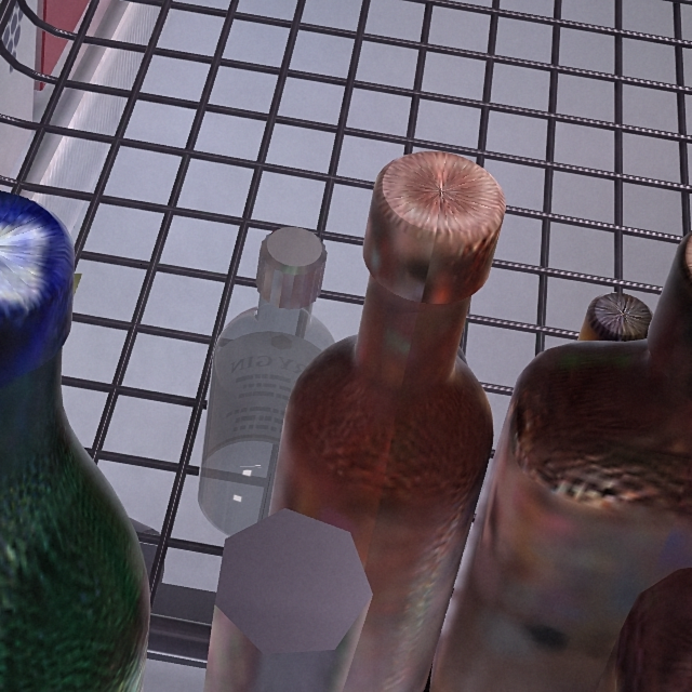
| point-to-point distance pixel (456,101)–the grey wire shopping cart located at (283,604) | 0.66 meters |
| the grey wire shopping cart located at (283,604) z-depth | 0.04 meters |
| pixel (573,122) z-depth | 0.69 meters |
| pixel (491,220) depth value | 0.40 meters |
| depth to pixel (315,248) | 0.49 meters |
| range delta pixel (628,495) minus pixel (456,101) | -0.26 meters |
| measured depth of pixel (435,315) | 0.42 meters |
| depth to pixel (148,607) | 0.40 meters |
